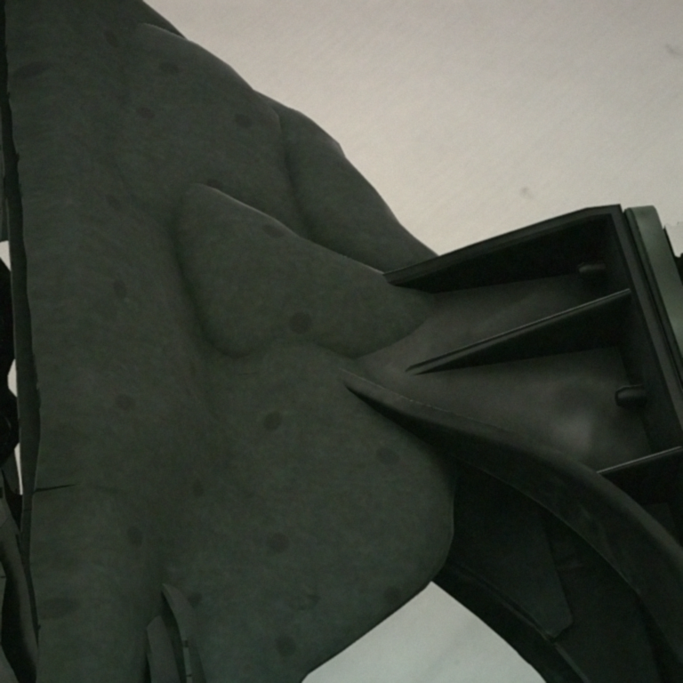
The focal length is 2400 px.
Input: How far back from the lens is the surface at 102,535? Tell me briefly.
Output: Close to 44.5 cm.
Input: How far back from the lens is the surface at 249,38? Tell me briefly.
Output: Close to 90.4 cm.
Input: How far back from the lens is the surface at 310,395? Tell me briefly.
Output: Close to 48.7 cm.
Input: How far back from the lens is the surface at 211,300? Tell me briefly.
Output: Close to 49.6 cm.
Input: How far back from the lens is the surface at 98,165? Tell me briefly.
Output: Close to 49.7 cm.
